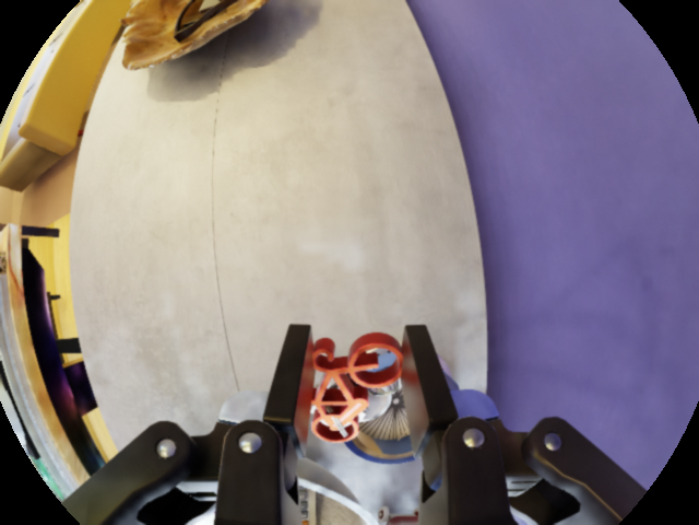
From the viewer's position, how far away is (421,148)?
0.667 ft

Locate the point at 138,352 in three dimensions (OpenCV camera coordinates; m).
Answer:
(-0.205, 0.087, 0.182)

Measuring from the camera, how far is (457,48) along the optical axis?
187 millimetres

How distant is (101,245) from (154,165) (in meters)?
0.104

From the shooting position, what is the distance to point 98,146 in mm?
181

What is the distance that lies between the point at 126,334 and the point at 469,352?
32.6 cm

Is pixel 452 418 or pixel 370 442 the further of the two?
pixel 370 442

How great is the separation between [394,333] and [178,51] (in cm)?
31.4

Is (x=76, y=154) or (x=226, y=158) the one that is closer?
(x=226, y=158)

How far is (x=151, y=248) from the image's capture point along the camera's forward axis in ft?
0.609

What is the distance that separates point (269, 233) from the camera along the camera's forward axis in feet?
0.635

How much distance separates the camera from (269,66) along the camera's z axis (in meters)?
0.197

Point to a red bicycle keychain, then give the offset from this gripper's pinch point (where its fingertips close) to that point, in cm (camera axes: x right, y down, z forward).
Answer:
(355,385), offset (0.0, 2.0, 1.0)

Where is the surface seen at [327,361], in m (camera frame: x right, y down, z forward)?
(-0.008, 0.035, 0.086)

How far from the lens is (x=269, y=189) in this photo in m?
0.194

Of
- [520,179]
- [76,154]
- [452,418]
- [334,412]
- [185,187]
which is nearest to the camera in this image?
[452,418]

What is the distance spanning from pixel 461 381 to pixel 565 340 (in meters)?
0.099

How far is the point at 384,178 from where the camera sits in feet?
0.658
